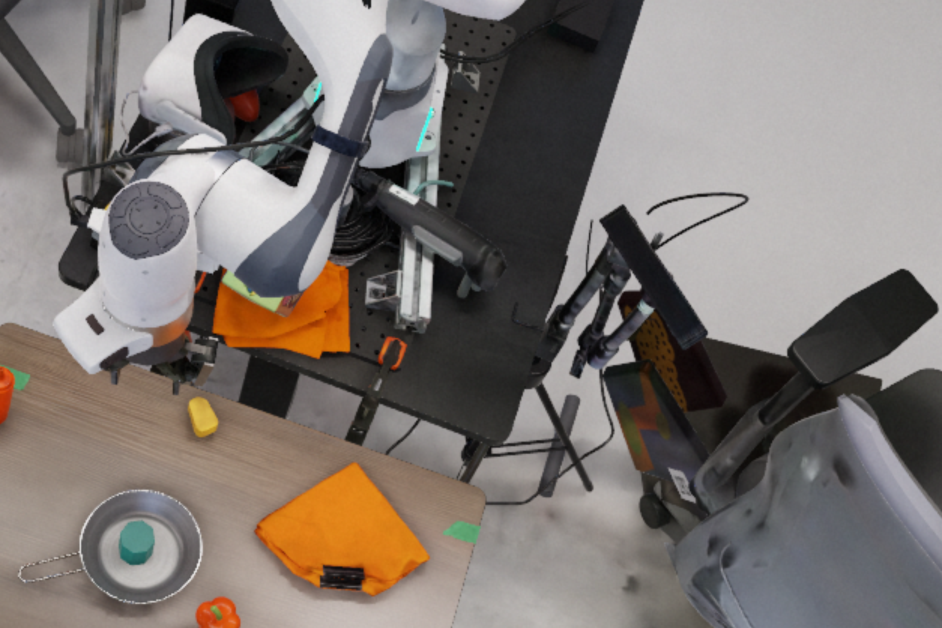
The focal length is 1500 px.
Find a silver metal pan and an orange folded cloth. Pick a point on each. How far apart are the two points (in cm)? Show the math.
Silver metal pan: pixel (99, 556), depth ≈ 169.3 cm
Orange folded cloth: pixel (320, 525), depth ≈ 175.3 cm
Difference in the image plane ≈ 24.8 cm
Depth difference = 175.3 − 169.3 = 6.0 cm
Straight-line distance = √(difference in the image plane² + depth difference²) = √(24.8² + 6.0²) = 25.5 cm
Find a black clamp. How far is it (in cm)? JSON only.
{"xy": [364, 418], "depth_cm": 187.6}
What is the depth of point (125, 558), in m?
1.687
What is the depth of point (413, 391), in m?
1.877
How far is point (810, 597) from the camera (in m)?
1.941
